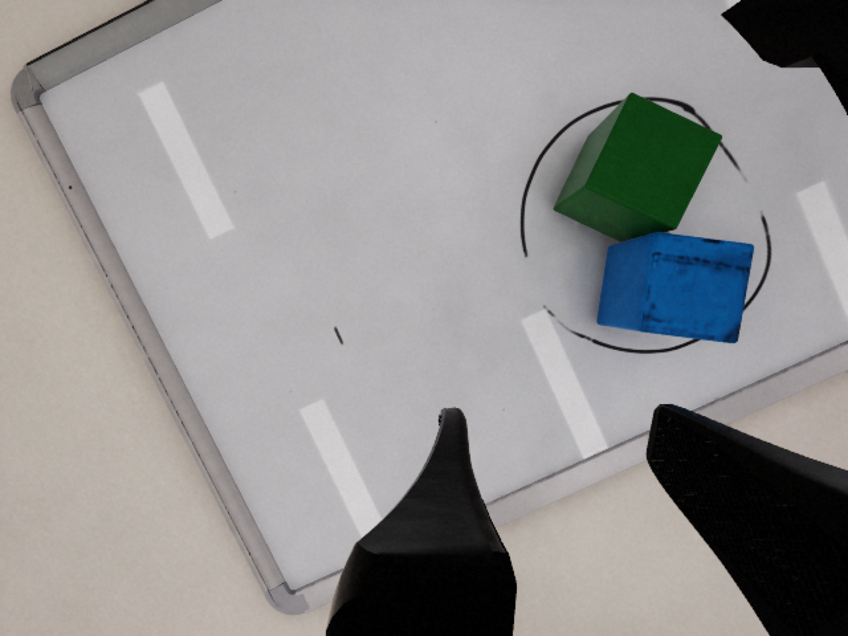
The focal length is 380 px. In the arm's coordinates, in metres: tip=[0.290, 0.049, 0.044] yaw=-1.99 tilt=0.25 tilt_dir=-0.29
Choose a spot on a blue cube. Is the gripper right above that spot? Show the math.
Blue cube: pixel (675, 284)
Going straight down, the gripper lands at: (493, 365)
Offset right in the picture: about 0.077 m
Offset up in the picture: about 0.048 m
Picture right, in the arm's axes = (cos(yaw), sin(yaw)) = (cos(-1.99), sin(-1.99)) = (-0.407, -0.913)
Picture up, in the arm's axes = (-sin(yaw), cos(yaw)) = (0.913, -0.407)
Move = offset right * picture right + offset up * picture up = 0.077 * (-0.407, -0.913) + 0.048 * (0.913, -0.407) = (0.012, -0.090) m
Goal = tip + move = (0.290, 0.049) + (0.012, -0.090) = (0.302, -0.041) m
Distance to move = sqrt(0.012^2 + (-0.090)^2) = 0.091 m
Lined up (within 0.02 m)? 0.091 >= 0.02, so no
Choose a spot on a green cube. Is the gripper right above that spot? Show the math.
Green cube: pixel (614, 167)
Going straight down, the gripper lands at: (493, 365)
Offset right in the picture: about 0.048 m
Offset up in the picture: about 0.101 m
Picture right, in the arm's axes = (cos(yaw), sin(yaw)) = (cos(-1.99), sin(-1.99)) = (-0.407, -0.913)
Picture up, in the arm's axes = (-sin(yaw), cos(yaw)) = (0.913, -0.407)
Move = offset right * picture right + offset up * picture up = 0.048 * (-0.407, -0.913) + 0.101 * (0.913, -0.407) = (0.073, -0.085) m
Goal = tip + move = (0.290, 0.049) + (0.073, -0.085) = (0.363, -0.036) m
Distance to move = sqrt(0.073^2 + (-0.085)^2) = 0.112 m
Lined up (within 0.02 m)? 0.112 >= 0.02, so no
